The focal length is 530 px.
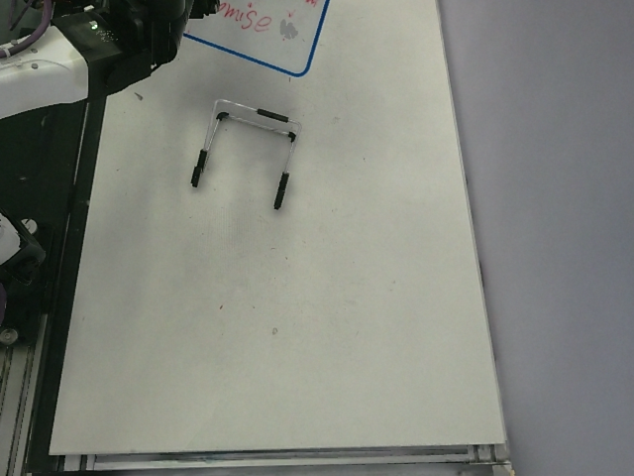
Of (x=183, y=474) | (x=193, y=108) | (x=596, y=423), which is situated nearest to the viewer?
(x=596, y=423)

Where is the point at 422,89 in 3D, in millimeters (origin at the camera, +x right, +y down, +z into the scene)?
(230, -322, 1154)

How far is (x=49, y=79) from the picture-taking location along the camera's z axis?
1.693 ft

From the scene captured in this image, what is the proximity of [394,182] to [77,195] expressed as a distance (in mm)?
581

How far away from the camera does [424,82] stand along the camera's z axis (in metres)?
1.163

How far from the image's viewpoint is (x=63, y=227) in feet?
2.880

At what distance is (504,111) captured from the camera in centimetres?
95.9

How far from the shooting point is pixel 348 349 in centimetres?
88.6

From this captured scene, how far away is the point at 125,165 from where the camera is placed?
941mm

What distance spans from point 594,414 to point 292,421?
0.425m

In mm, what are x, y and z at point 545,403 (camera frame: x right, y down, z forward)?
(343, 248, 797)

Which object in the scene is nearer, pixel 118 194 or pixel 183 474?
pixel 183 474

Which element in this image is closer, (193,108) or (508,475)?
(508,475)

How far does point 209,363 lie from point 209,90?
530 millimetres

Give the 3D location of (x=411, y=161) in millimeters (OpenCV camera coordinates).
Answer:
(191, -155, 1070)

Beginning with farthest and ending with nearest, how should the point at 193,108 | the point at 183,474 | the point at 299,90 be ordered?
the point at 299,90
the point at 193,108
the point at 183,474

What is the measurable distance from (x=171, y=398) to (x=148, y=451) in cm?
7.9

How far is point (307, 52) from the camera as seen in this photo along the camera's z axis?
2.754 ft

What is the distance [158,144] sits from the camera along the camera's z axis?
38.24 inches

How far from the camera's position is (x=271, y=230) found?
94.6 cm

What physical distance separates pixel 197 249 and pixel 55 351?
26.6cm

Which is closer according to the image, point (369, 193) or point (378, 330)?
point (378, 330)

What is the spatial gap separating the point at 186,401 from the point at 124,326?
0.500 feet
